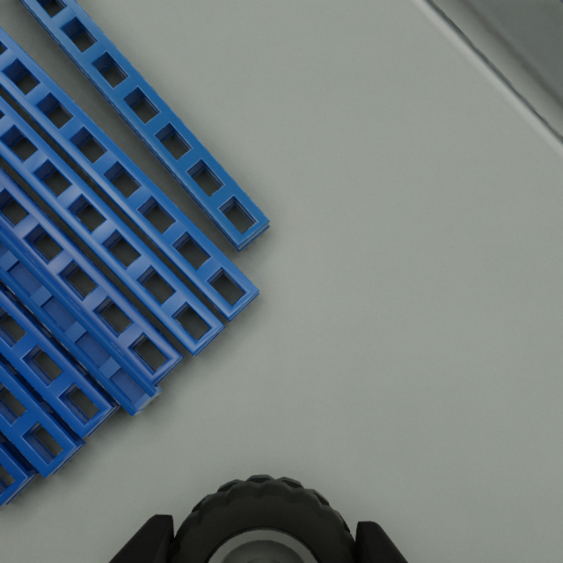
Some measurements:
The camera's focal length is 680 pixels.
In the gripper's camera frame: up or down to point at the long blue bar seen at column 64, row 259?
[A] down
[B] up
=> B
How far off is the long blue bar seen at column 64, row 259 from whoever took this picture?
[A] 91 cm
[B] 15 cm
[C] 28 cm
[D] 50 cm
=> B
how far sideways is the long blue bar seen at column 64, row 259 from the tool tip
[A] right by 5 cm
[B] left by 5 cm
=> B
